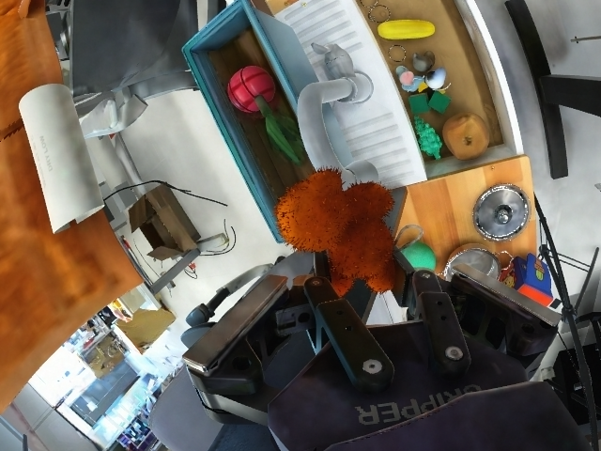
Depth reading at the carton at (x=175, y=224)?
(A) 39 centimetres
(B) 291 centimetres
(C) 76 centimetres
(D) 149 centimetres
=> (D)
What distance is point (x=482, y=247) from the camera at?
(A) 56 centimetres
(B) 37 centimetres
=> (B)
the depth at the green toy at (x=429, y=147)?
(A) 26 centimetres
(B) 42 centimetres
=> (B)
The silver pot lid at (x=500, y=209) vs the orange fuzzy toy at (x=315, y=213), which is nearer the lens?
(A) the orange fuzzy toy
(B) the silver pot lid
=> (A)
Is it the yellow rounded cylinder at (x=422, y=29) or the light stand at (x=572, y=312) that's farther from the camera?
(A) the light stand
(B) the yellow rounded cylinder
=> (A)
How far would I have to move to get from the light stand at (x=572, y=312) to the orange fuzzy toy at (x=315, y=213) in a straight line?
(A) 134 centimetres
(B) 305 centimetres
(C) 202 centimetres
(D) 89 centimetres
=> (D)
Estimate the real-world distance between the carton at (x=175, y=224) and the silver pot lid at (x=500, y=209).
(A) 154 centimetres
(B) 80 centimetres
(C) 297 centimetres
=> (A)
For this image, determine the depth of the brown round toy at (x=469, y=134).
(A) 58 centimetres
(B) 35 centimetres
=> (B)
